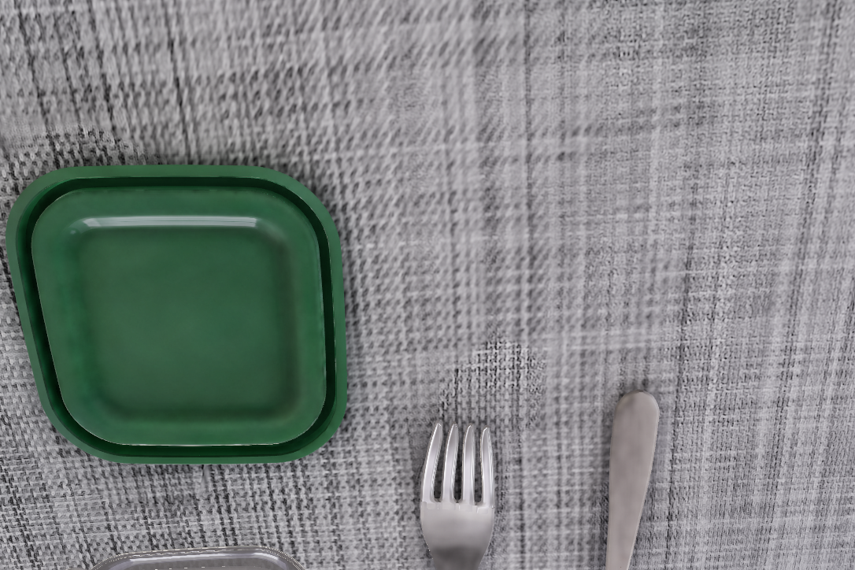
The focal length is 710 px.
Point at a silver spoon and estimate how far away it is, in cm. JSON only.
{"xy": [638, 455], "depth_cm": 21.7}
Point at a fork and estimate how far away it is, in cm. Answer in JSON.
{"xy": [457, 530], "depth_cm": 22.8}
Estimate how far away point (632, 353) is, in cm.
21.0
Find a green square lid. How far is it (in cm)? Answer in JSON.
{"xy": [211, 309], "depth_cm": 20.0}
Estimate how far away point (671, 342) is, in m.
0.21
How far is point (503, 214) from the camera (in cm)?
19.4
